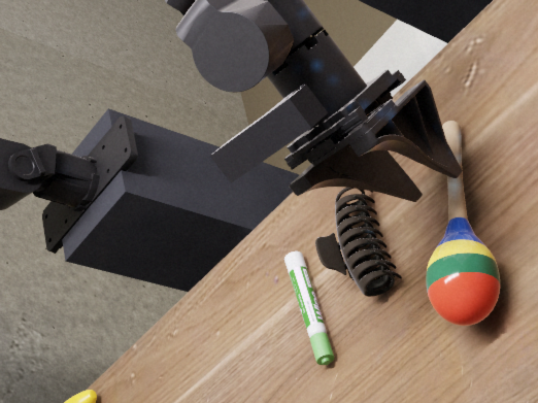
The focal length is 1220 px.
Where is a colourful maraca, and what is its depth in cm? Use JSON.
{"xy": [466, 271], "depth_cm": 92.5}
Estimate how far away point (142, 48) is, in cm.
273.1
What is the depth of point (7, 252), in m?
2.090
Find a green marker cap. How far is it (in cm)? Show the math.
Position in the image: (324, 344)
Edge pixels: (316, 333), (327, 364)
Size in the image = √((327 − 316)² + (364 − 333)²) = 33 px
True size ≈ 3.0 cm
Depth = focal length × true size ÷ size in the image = 1220 × 3.0 ÷ 33 = 110.9 cm
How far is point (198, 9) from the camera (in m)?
0.838
